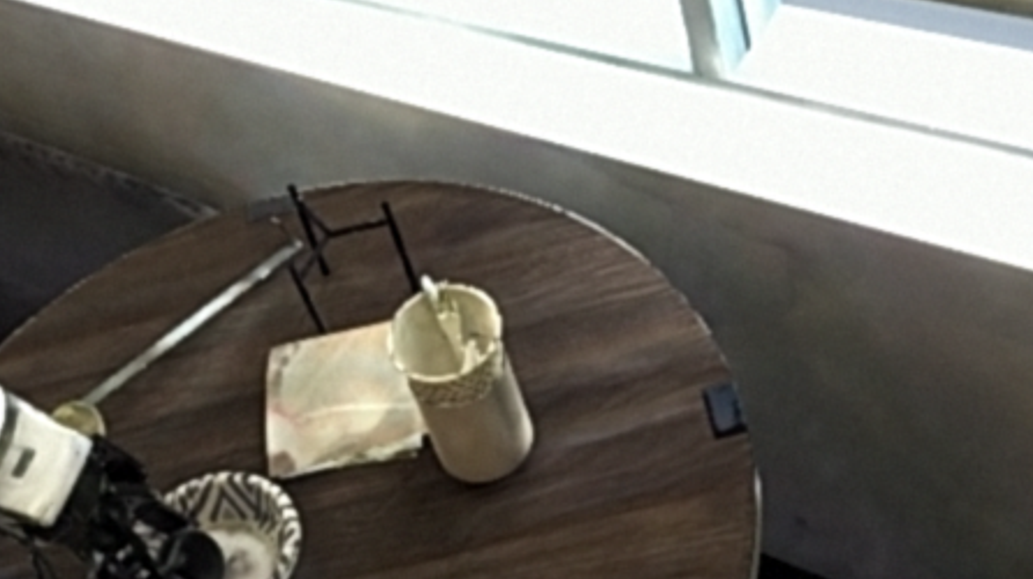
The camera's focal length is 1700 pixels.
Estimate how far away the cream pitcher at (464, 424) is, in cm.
133.9
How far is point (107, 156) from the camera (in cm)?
263.4
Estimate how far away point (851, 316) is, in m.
1.83
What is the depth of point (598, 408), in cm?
137.7
